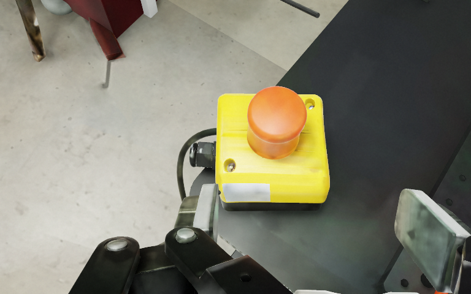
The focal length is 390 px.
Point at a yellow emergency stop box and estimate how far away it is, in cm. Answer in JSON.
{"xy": [274, 168], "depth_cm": 26.1}
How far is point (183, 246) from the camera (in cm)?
10.7
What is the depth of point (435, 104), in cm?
35.6
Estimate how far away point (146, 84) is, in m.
1.256
